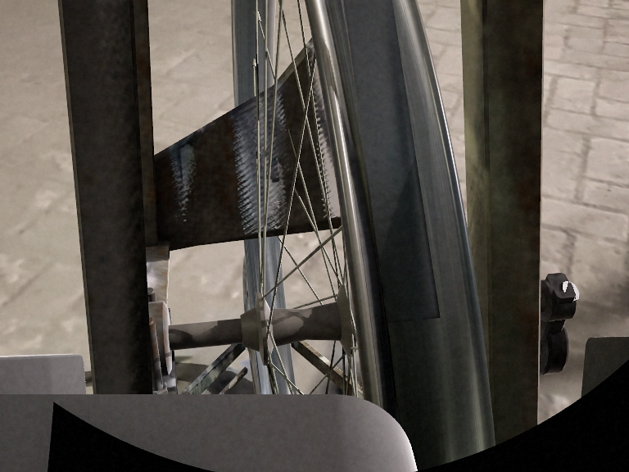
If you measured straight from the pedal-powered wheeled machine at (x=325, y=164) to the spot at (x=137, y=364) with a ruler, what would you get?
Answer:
0.343 meters
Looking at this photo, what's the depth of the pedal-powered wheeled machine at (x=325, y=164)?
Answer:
0.649 meters
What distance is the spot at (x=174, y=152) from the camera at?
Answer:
0.612 meters
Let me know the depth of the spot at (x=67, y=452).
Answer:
0.017 meters
